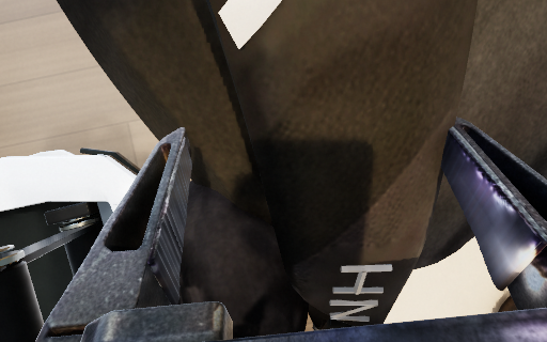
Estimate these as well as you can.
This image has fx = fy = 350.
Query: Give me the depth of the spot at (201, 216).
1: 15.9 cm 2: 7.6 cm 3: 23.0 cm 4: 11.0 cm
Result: 1
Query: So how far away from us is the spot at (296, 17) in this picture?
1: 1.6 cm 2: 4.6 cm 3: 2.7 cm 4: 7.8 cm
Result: 4
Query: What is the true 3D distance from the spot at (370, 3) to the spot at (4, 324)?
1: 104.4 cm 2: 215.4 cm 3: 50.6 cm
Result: 3
